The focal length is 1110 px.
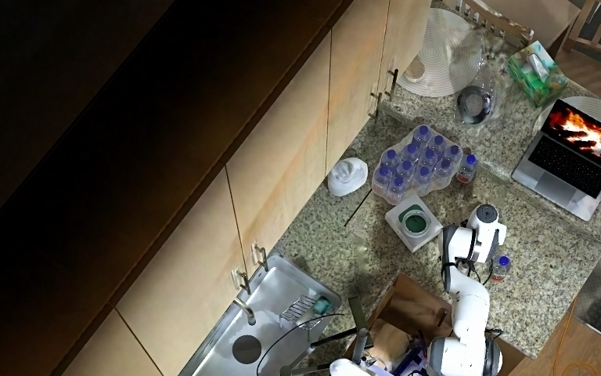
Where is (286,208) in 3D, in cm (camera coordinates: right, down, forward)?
(-4.0, 6.1, 328.4)

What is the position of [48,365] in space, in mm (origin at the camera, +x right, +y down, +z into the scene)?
(-520, 366, 2301)

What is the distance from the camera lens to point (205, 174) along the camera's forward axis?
8.021ft

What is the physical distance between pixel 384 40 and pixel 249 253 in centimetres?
71.6

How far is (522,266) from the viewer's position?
402.0 centimetres

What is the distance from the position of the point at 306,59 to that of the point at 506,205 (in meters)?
1.76

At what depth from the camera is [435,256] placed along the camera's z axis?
13.238 ft

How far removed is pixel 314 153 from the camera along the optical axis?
3.18m

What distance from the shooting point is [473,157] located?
397.1cm

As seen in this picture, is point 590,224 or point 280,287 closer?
point 590,224

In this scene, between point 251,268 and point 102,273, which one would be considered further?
point 251,268

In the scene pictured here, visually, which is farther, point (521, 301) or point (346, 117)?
point (521, 301)

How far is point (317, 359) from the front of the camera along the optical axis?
3.91 metres

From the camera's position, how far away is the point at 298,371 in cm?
368.3

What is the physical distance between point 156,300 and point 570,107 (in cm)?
186.9

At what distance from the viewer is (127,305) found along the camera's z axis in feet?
7.97

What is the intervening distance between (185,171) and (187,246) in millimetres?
215
